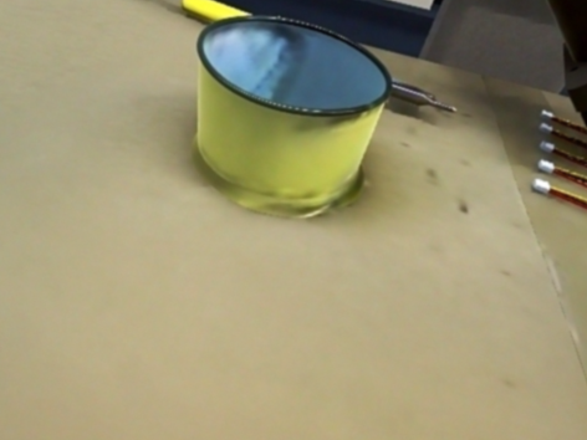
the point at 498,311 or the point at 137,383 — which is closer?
the point at 137,383

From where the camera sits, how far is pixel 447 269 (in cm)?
15.5

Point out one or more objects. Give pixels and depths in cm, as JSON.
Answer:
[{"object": "yellow soldering gun", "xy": [193, 3], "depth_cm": 28.9}]

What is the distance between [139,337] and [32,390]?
2.9 centimetres

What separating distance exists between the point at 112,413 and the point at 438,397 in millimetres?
92

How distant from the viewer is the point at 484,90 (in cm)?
30.0

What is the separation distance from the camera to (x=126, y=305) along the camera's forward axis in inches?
4.51

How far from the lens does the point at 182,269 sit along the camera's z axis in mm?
129

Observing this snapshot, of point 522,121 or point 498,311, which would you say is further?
point 522,121

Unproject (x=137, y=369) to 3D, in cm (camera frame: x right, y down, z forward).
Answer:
(-4.4, 4.2, 10.2)

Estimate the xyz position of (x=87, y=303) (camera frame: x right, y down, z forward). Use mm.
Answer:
(-64, 26, 112)

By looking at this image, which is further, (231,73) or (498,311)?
(231,73)

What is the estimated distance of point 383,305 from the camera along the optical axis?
0.447 feet

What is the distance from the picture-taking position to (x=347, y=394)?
11.1 cm

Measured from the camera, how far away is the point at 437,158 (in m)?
0.215

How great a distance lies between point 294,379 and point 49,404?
65mm

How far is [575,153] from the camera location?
0.251m

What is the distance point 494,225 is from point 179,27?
252 mm
